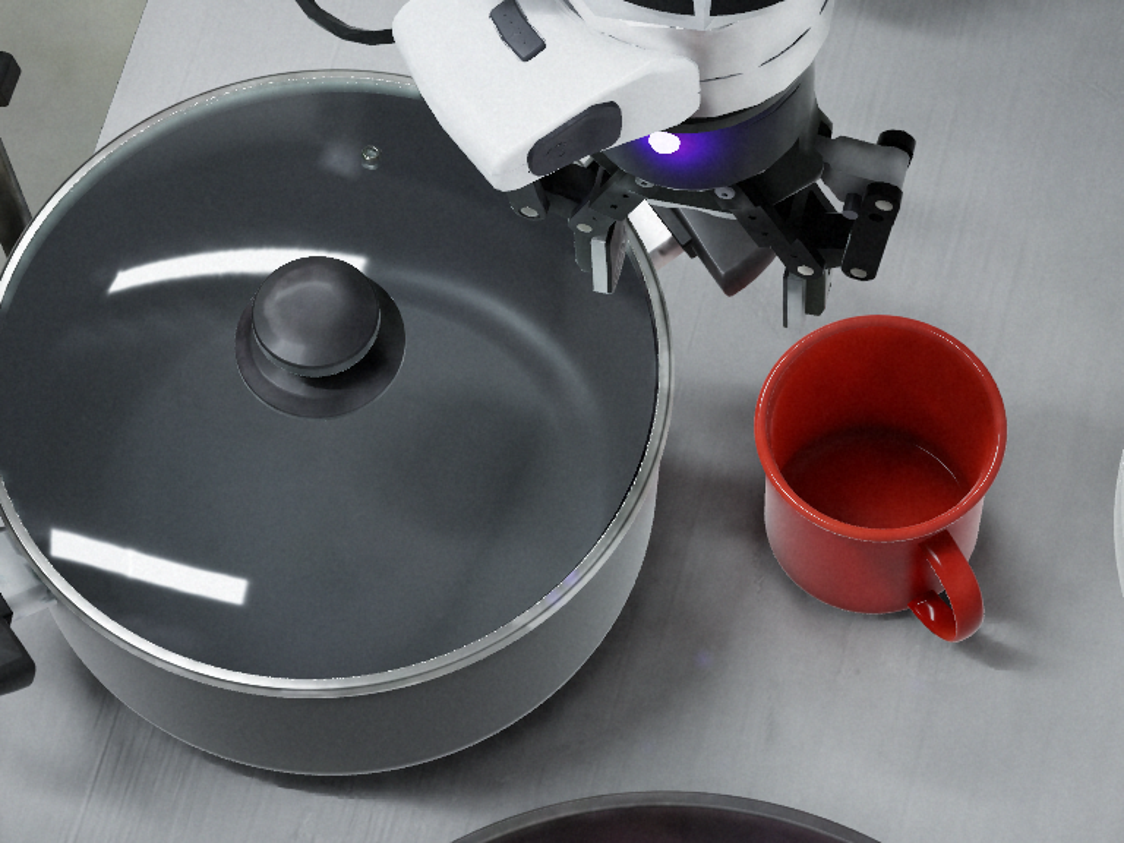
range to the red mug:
1.6 m
